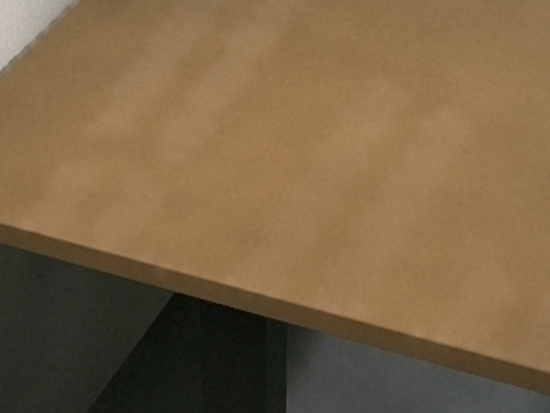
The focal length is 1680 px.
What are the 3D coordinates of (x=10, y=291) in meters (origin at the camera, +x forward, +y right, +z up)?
(2.127, -0.336, -0.109)

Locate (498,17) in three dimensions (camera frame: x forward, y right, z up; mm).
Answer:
(1941, 257, 218)

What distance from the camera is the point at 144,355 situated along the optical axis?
256.3 centimetres

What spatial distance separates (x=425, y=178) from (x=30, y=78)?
17.95 inches

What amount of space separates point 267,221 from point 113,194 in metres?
0.158

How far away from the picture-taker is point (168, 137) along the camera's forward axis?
5.688 feet

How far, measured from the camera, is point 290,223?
161.5 cm

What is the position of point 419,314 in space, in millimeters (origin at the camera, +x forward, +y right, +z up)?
(1508, 128, -96)

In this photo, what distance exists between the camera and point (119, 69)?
6.046ft

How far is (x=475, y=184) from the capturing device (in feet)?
5.481

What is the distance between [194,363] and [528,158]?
96.6 cm

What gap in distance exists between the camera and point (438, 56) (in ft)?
6.134

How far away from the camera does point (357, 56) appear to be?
186.8 centimetres

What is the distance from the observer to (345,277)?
5.084 feet

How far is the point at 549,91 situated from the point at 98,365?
0.921 meters

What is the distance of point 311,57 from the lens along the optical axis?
1.865 metres
